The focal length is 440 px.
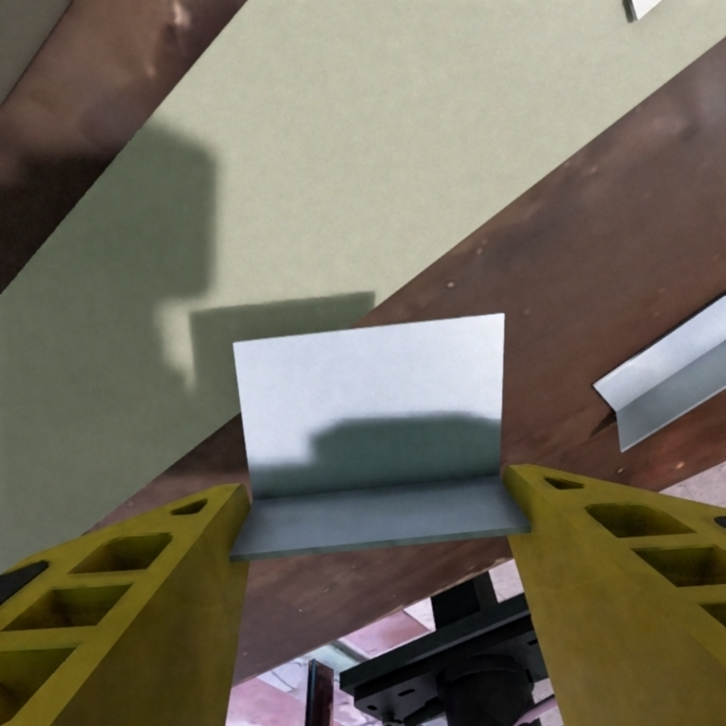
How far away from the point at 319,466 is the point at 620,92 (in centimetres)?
11.6

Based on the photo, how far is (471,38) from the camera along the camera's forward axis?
10.1cm

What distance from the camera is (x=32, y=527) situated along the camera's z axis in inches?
7.17

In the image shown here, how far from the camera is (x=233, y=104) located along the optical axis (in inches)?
4.18

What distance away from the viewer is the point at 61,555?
6.6 centimetres

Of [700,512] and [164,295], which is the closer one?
[700,512]

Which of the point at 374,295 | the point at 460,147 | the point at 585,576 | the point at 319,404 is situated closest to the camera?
the point at 585,576

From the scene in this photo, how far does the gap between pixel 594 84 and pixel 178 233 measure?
11.4 cm

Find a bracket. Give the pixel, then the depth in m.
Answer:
(423, 409), 0.094 m

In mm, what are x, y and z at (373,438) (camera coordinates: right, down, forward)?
(2, 16, 95)

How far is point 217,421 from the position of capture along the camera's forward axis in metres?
0.156

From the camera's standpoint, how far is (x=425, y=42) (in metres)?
0.101

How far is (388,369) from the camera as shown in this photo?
0.091 metres

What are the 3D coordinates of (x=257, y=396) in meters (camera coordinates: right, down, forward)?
(-0.022, 0.007, 0.093)

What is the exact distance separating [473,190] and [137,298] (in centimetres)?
10.2

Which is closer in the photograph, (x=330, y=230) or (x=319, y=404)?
(x=319, y=404)

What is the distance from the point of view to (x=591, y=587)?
2.39 inches

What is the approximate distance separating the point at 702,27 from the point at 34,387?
0.697 ft
